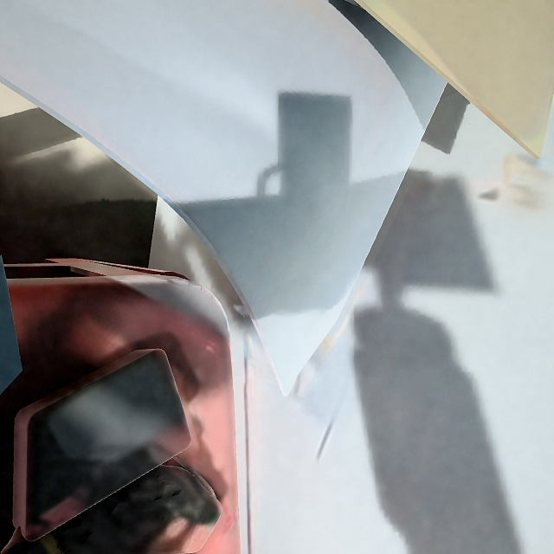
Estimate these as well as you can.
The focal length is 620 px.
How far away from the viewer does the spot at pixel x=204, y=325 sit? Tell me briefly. That's 455 mm.
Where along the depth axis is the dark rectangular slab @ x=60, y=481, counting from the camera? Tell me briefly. Depth: 347 mm.
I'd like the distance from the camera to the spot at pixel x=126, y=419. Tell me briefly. I'd say 370 mm.
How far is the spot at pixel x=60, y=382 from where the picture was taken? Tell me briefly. It's roughly 401 mm from the lens.
